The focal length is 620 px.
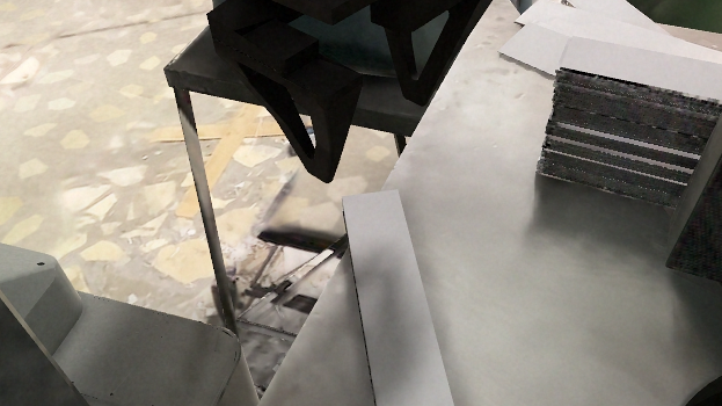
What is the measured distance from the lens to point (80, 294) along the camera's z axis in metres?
1.00

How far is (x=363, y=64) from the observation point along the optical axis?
735mm

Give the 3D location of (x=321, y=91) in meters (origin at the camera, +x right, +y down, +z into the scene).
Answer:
(-0.014, -0.040, 0.221)

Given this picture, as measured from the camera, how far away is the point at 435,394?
0.971ft

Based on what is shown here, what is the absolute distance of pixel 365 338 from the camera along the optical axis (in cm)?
31.9

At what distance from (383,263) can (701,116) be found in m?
0.19

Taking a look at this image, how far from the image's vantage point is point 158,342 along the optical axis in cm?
93.4

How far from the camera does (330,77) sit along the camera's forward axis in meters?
0.23

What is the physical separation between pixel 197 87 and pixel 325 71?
61.3 cm

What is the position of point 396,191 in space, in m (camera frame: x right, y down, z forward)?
(0.023, -0.007, 0.391)

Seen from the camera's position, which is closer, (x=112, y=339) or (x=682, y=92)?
(x=682, y=92)

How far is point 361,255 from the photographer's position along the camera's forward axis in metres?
0.36

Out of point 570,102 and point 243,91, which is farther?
point 243,91

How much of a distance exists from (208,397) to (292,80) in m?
0.74

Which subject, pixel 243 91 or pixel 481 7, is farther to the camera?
pixel 243 91

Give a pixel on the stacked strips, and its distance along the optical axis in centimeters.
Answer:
(583, 60), 36.1 centimeters

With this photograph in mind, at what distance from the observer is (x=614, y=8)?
56.3cm

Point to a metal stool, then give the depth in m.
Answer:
[216,74], 0.786 m

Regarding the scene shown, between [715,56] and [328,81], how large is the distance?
1.351 ft
